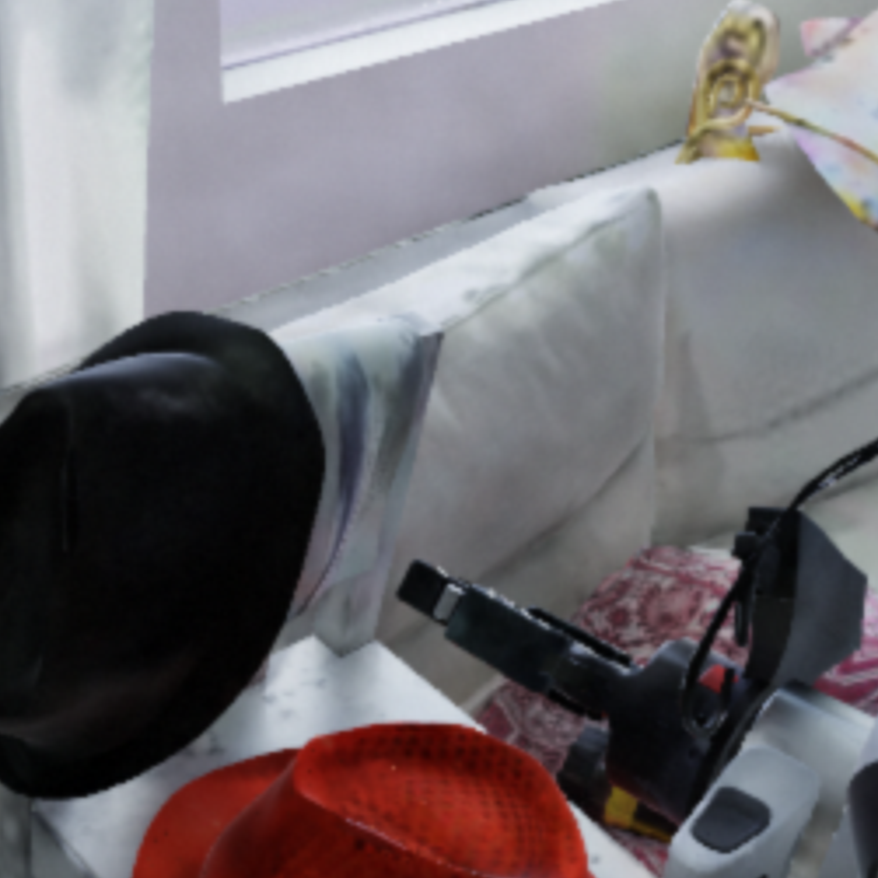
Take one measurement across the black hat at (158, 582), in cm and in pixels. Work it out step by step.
True span ≈ 18.6 cm
Endpoints: (0, 423), (254, 678)
Span in the image = √((254 - 0)² + (678 - 423)²) = 360 px
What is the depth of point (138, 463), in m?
0.701
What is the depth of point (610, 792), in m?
1.054
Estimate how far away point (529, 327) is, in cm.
120.8
